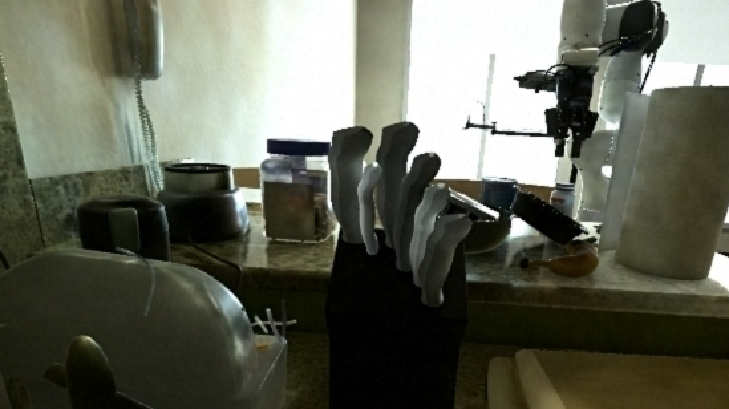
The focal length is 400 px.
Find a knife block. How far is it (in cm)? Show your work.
Location: (408, 337)
Endpoints: (328, 328), (463, 336)
Apparent size = √((463 - 328)² + (336 - 328)²) = 135 px
Physical size ≈ 12.9 cm
Distance = focal length · physical size / apparent size = 400 · 12.9 / 135 = 38.2 cm
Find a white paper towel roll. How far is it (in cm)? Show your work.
Location: (675, 229)
Endpoints: (660, 277), (695, 86)
Apparent size = √((695 - 660)² + (277 - 86)²) = 194 px
Physical size ≈ 28.0 cm
Distance = focal length · physical size / apparent size = 400 · 28.0 / 194 = 57.7 cm
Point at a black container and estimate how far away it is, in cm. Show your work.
Location: (531, 214)
Endpoints: (515, 198), (574, 238)
Apparent size = √((574 - 515)² + (238 - 198)²) = 71 px
Physical size ≈ 12.1 cm
Distance = focal length · physical size / apparent size = 400 · 12.1 / 71 = 68.2 cm
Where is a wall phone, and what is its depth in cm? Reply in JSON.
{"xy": [121, 12], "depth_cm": 74.7}
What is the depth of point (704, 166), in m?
0.578
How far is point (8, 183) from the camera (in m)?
0.556
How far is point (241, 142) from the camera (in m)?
1.349
